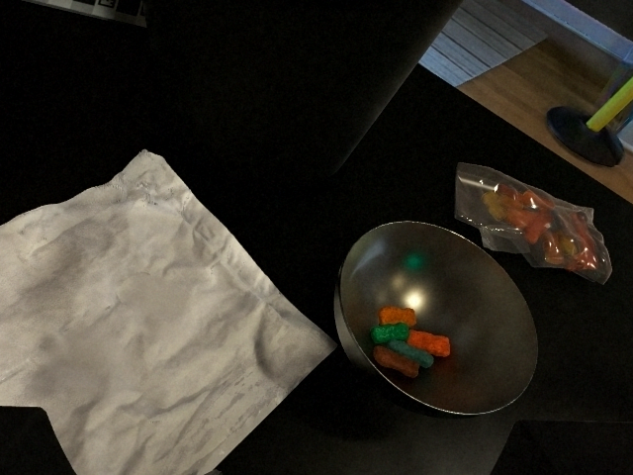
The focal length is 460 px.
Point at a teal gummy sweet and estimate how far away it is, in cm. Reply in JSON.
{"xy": [406, 349], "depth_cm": 30.0}
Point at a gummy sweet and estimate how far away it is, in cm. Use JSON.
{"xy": [441, 349], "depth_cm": 30.2}
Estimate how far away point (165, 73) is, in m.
0.311
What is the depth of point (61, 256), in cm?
28.0
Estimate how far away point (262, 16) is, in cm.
23.1
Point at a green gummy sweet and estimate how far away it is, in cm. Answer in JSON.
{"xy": [381, 332], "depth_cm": 30.5}
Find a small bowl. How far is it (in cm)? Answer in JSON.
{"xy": [459, 381], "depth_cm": 28.9}
